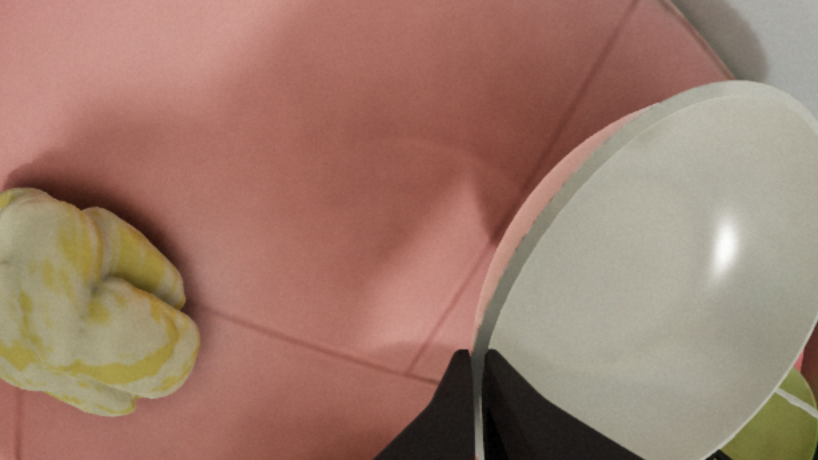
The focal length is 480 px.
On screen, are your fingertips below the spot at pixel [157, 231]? Yes.
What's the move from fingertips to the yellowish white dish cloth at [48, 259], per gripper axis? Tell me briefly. About 0.130 meters left, 0.024 meters up and 0.008 meters forward.
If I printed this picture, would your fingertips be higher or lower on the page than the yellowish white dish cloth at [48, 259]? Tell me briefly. The fingertips are lower in the picture.
